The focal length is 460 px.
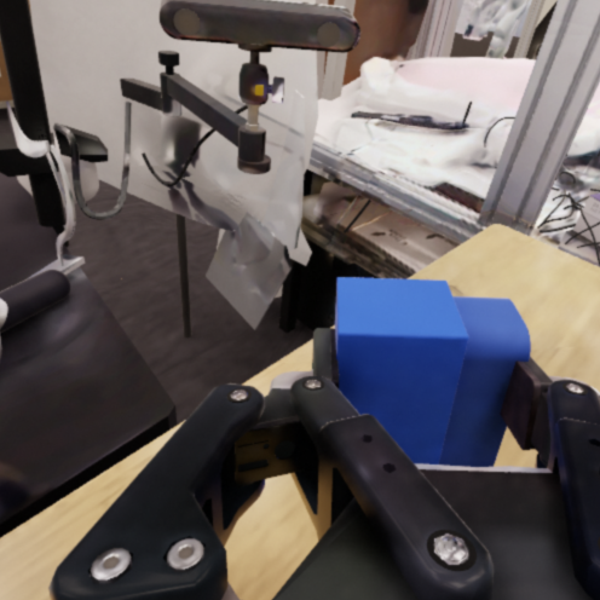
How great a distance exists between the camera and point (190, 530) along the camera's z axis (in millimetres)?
77

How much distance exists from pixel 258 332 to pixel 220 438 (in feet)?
4.617

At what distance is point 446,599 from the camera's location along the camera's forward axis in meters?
0.063

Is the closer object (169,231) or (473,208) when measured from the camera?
(473,208)

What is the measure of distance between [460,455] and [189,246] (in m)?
1.788

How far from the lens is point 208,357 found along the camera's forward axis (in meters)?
1.396

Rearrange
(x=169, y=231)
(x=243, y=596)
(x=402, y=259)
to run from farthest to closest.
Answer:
(x=169, y=231) > (x=402, y=259) > (x=243, y=596)

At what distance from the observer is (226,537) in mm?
107

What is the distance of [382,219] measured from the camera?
106.0 centimetres

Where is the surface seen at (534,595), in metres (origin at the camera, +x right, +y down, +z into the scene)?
(0.034, 0.042, 0.068)

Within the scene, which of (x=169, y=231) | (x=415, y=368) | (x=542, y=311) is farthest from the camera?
(x=169, y=231)

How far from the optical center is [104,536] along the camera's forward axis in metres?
0.076

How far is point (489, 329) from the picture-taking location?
13.8cm

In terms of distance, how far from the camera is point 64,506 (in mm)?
265

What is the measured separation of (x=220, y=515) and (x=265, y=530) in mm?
179

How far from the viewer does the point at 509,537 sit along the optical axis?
77 millimetres

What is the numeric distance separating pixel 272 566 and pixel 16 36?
0.512 meters

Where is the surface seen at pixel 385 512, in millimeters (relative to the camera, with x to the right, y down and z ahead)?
(14, 34, 75)

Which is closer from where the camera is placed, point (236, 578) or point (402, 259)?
point (236, 578)

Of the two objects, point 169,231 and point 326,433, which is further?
point 169,231

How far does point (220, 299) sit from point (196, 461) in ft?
5.058

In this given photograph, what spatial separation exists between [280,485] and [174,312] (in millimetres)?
1319

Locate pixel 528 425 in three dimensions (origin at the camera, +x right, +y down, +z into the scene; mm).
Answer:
(64, 35, 129)
